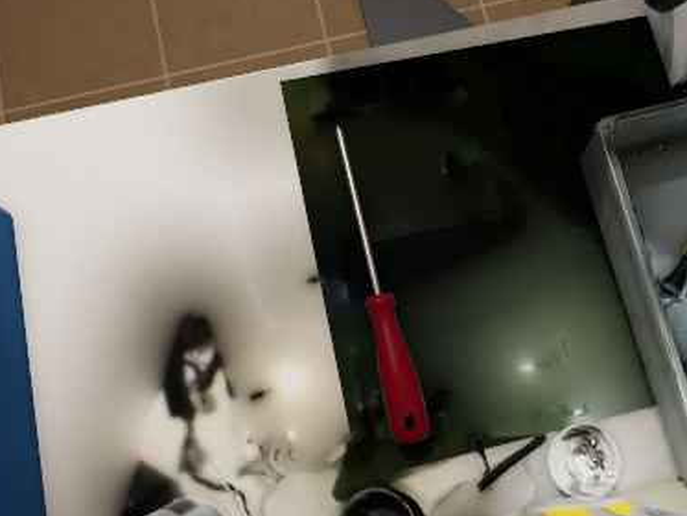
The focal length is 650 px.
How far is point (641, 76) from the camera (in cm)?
56.4
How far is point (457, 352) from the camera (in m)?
0.510
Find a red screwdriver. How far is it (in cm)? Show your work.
Position in the image: (409, 395)
Endpoints: (337, 134), (414, 441)
Apparent span = √((414 - 337)² + (441 - 134)²) = 317 px
True span ≈ 25.3 cm
Depth = focal length × true span / apparent span = 650 × 25.3 / 317 = 51.9 cm
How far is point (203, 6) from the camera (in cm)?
150.8
